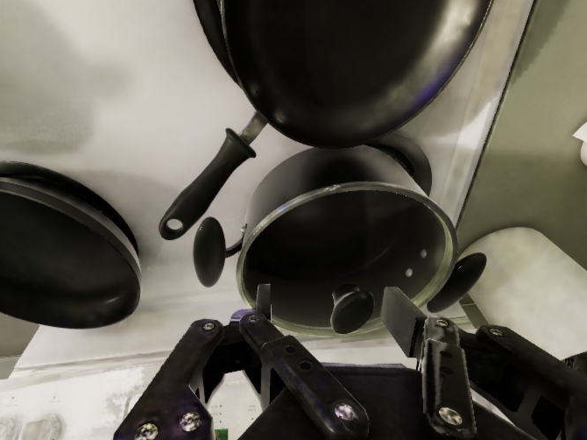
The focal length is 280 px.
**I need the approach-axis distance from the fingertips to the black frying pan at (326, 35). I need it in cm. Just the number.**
13.7

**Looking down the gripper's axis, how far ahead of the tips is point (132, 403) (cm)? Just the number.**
14.2

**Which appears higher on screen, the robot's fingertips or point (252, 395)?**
the robot's fingertips

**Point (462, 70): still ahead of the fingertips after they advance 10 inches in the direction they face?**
no

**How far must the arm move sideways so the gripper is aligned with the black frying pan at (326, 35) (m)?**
0.013 to the right

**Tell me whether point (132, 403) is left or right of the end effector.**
left

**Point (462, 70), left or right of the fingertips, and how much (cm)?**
15.6 to the right

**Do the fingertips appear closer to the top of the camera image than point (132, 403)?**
yes

